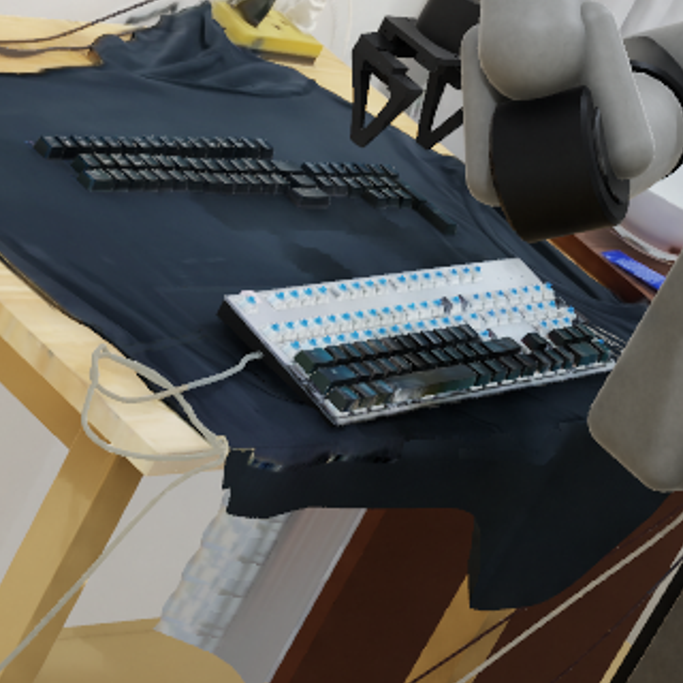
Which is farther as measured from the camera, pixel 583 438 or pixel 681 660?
pixel 583 438

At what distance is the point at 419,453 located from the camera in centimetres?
244.3

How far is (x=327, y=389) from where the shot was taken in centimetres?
237.8

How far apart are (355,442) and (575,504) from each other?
1.159ft

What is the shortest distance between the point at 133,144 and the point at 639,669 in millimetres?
606

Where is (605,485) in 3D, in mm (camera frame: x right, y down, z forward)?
(217, 119, 2697)

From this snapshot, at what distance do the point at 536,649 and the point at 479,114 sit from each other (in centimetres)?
156.8

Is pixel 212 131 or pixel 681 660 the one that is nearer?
pixel 681 660

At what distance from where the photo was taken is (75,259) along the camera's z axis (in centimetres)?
242.0

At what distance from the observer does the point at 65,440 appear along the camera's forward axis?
7.665ft

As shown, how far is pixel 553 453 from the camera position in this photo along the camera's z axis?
257.5 centimetres

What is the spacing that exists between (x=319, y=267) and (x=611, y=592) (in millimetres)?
994

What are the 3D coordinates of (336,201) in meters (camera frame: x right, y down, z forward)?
(-0.005, -0.118, 2.774)

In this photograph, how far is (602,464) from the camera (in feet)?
8.76

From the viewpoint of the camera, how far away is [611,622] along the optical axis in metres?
3.56

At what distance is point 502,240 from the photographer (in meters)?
2.88

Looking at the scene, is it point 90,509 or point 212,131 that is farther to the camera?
point 212,131
